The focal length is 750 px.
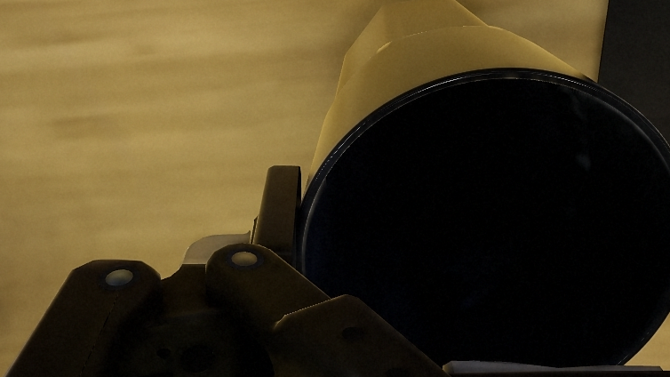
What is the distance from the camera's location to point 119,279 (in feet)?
0.36

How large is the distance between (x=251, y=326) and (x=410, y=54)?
7.3 centimetres

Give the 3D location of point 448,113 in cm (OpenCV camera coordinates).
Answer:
(4.0, -2.6, 26.2)

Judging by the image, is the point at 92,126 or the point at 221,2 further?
the point at 92,126

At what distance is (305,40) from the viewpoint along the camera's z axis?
267 mm

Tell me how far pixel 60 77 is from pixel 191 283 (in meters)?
0.18

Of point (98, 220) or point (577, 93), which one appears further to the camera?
point (98, 220)

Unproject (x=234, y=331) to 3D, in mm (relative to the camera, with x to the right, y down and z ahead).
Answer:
(-16, 22, 116)

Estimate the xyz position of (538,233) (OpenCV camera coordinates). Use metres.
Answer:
(0.054, 0.012, 0.197)

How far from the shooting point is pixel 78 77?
10.78 inches

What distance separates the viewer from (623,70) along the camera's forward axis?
0.884 ft

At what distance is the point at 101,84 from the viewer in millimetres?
275

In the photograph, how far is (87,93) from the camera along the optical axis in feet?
0.91

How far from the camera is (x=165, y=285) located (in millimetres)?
120

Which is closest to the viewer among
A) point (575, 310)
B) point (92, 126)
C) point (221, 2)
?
point (575, 310)

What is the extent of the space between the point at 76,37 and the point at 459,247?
0.514ft

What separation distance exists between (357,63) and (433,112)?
5.7 centimetres

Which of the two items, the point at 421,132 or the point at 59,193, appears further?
the point at 59,193

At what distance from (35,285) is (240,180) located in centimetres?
10.1

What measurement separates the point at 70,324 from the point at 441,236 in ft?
0.42

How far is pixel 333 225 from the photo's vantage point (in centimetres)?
18.6

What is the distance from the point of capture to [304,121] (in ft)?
0.92

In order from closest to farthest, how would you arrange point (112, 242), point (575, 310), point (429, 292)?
point (575, 310) < point (429, 292) < point (112, 242)
